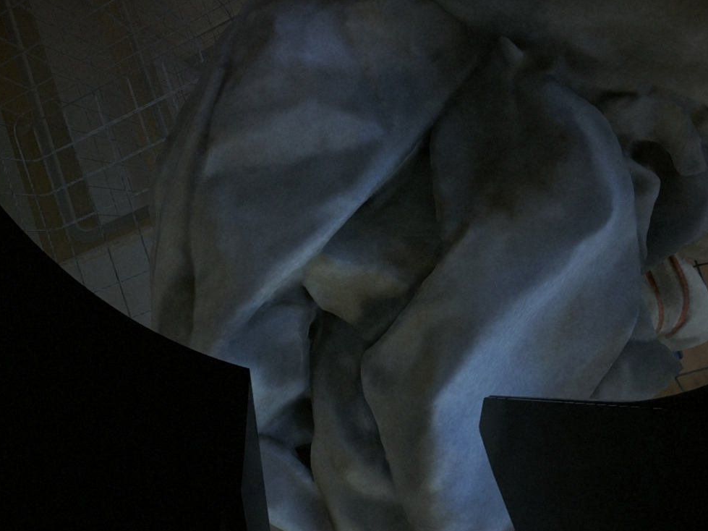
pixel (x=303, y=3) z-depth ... 19.9 centimeters.
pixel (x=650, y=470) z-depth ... 5.8 centimeters.
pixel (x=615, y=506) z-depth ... 6.6 centimeters.
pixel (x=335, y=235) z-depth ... 19.2 centimeters.
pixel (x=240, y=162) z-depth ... 18.1 centimeters.
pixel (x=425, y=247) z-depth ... 18.4 centimeters.
